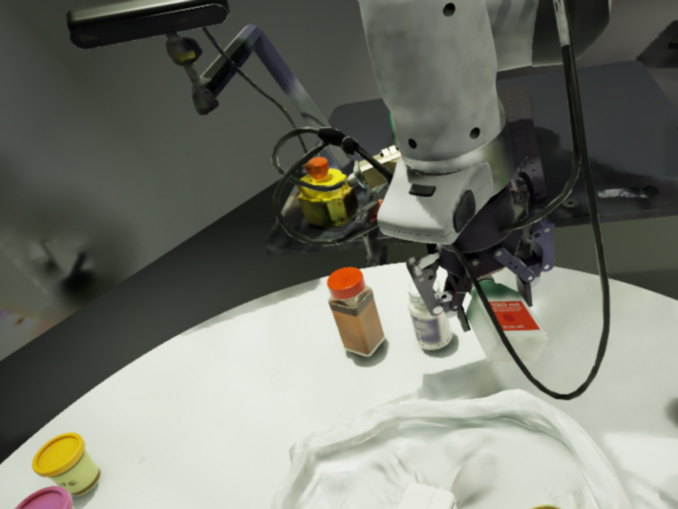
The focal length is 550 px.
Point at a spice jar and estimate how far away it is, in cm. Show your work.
Pixel: (365, 340)
Opposite edges: (337, 329), (380, 317)
Span in pixels = sqrt((380 - 337)^2 + (329 - 317)^2) = 45 px
Physical span: about 5.5 cm
Depth = focal length * physical span / span in pixels = 550 * 5.5 / 45 = 67.2 cm
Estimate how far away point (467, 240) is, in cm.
46.3
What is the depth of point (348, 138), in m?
0.45
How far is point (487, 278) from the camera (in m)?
0.59
